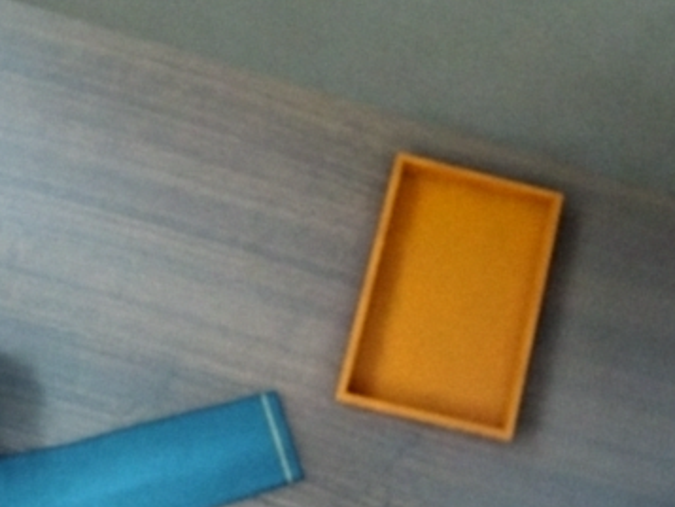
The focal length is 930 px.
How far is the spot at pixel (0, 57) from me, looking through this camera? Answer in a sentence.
The depth is 122.1 centimetres.

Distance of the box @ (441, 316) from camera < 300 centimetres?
Yes.

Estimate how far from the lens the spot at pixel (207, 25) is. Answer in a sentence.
I'd estimate 112.2 centimetres.

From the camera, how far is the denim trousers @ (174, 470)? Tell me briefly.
Around 109.2 centimetres.

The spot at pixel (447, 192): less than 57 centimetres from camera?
No.

